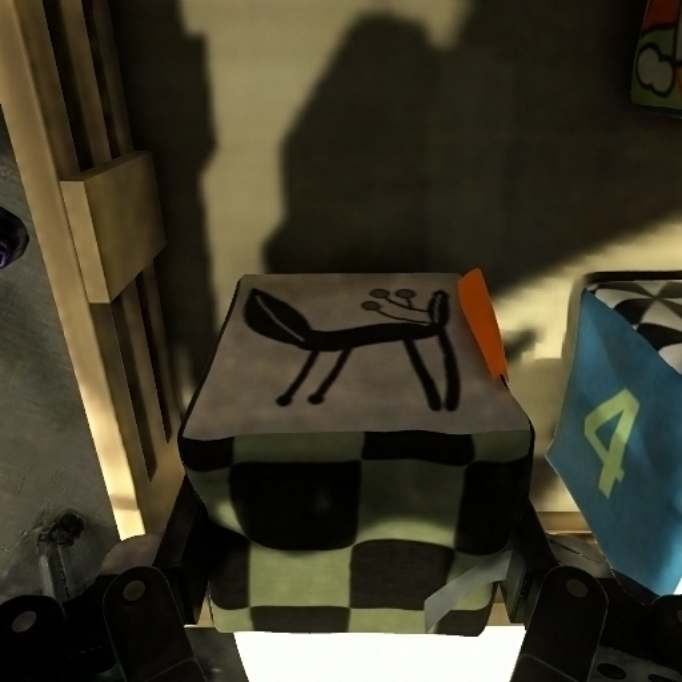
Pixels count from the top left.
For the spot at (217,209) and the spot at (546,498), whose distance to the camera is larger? spot at (546,498)
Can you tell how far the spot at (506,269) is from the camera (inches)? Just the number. 7
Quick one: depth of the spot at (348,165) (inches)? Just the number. 6
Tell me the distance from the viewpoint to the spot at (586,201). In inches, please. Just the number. 7
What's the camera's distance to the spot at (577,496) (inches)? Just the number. 7
